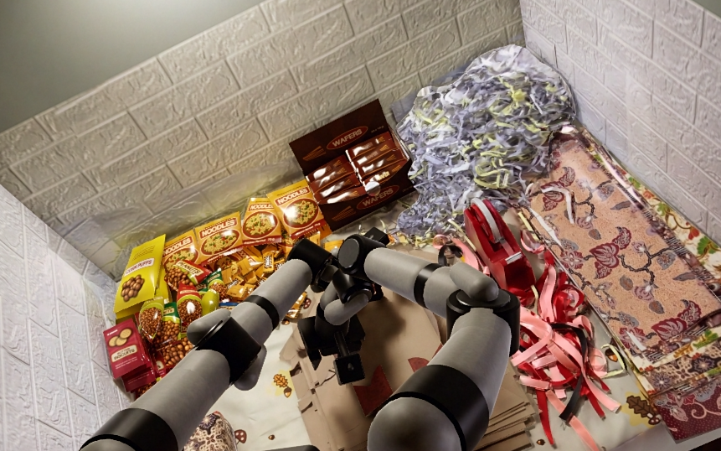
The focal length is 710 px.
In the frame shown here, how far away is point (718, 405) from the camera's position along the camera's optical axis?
111.1 cm

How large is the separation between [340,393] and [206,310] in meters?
0.34

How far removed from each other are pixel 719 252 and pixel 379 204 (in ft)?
2.17

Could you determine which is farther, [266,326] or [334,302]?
[334,302]

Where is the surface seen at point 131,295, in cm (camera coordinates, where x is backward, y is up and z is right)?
(-146.2, -14.4, -47.3)

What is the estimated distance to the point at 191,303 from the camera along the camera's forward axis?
144.3cm

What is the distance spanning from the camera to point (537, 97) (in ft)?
4.91

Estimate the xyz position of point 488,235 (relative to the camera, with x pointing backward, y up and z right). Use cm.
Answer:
(-139.6, -2.0, 25.0)

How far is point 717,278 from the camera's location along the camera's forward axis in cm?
122.7

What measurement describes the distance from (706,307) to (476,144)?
20.82 inches

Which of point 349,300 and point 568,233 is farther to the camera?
point 568,233

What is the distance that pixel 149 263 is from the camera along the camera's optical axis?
1.49m

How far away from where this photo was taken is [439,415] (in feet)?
2.03

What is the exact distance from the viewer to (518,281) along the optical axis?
1.31 m

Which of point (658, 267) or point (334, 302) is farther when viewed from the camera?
point (658, 267)

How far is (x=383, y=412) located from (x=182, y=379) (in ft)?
1.03

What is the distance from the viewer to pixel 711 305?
3.890ft
